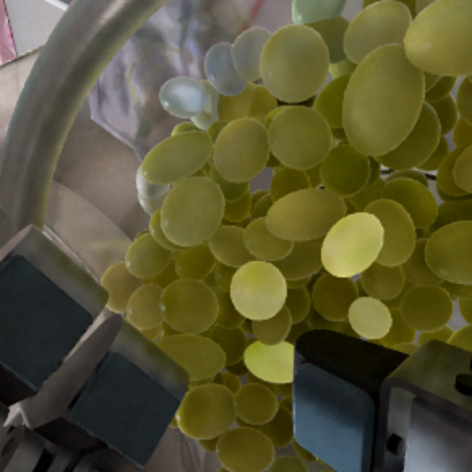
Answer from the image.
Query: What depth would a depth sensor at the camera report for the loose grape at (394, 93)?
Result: 10.0 cm from the camera.
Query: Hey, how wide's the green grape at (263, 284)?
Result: I'd put it at 1.8 cm.
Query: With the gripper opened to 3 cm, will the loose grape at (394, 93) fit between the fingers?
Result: Yep
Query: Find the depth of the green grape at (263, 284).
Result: Looks like 13.4 cm.
